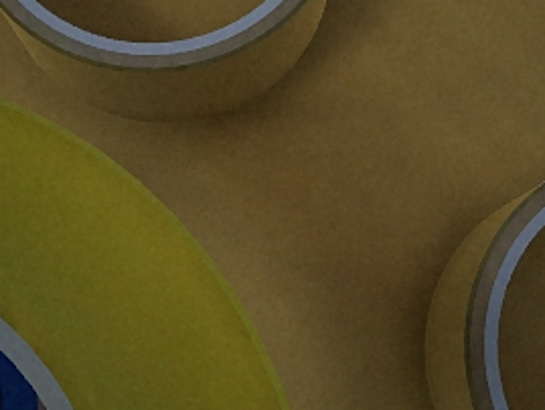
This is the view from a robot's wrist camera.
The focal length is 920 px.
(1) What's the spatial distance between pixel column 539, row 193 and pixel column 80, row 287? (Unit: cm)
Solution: Straight line: 12.2cm.
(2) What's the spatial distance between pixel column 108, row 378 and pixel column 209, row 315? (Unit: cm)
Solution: Straight line: 1.4cm.
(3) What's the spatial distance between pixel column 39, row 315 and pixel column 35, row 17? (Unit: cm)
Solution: Straight line: 11.1cm.
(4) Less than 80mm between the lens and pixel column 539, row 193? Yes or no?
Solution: No
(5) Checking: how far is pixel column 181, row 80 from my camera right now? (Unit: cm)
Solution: Depth: 21.1cm.
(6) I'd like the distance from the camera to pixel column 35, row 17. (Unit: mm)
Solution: Pixel column 35, row 17 sits about 204mm away.
